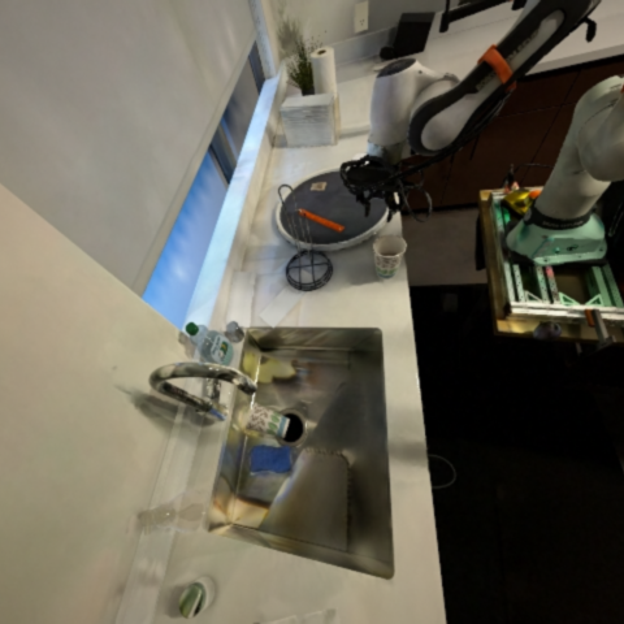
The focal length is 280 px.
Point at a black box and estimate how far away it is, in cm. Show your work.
Pixel: (406, 40)
Endpoints: (396, 28), (427, 38)
Apparent size = sqrt((427 - 396)**2 + (38 - 28)**2) = 33 px
Real size ~ 17.8 cm
Distance from the camera = focal length * real size / apparent size = 280 * 17.8 / 33 = 151.0 cm
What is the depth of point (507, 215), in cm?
93.2
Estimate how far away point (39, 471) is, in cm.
42.4
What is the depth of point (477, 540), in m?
1.14
